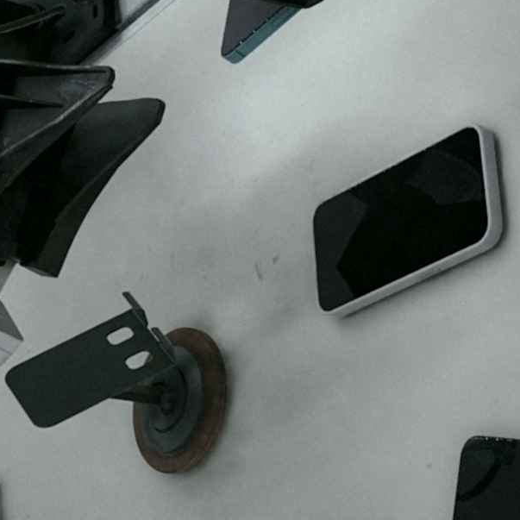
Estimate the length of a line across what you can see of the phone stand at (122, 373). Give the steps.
Real size ≈ 11.8 cm
Opposite edges: (50, 347), (224, 411)
Size in pixels = sqrt((224 - 50)^2 + (411 - 347)^2) = 185 px
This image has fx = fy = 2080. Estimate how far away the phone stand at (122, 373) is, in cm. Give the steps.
Distance = focal length * real size / size in pixels = 2080 * 11.8 / 185 = 132.7 cm
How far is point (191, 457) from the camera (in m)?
1.32
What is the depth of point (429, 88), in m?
1.22
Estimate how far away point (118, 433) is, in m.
1.41
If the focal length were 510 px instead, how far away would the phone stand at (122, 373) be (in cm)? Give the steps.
Distance = focal length * real size / size in pixels = 510 * 11.8 / 185 = 32.5 cm
